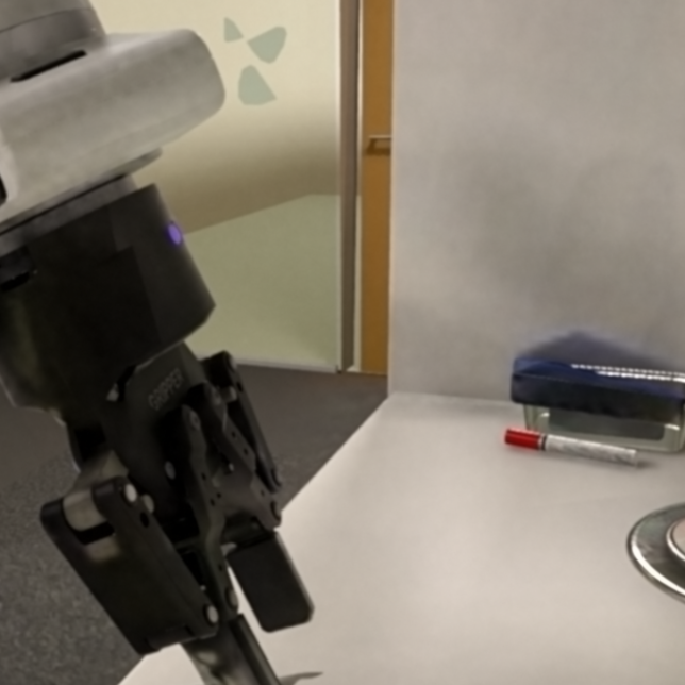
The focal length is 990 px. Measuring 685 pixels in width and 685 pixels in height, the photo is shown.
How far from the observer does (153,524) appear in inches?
10.81

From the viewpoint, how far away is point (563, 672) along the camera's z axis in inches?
24.75

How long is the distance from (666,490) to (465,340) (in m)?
0.30

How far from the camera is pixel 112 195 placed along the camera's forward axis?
296 millimetres

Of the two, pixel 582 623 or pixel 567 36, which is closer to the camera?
pixel 582 623

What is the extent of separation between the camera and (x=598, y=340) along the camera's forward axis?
1.09 metres

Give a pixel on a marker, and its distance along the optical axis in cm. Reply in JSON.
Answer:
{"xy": [627, 458], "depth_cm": 95.4}

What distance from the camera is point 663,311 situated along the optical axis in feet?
3.49

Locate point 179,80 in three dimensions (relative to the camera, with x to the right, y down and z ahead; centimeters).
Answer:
(-4.1, -6.4, 24.7)

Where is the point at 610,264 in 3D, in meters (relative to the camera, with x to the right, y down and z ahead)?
(0.271, -0.077, 1.068)

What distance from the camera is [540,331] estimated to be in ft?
3.63

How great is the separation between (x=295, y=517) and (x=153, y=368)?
54.6 cm

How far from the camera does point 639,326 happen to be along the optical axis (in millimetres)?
1073

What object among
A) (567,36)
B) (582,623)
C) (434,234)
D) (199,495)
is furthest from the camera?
(434,234)

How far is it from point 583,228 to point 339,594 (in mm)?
520

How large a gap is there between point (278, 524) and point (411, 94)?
799mm

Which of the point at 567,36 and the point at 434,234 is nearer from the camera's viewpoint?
the point at 567,36

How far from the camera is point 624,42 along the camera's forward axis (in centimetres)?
101.4
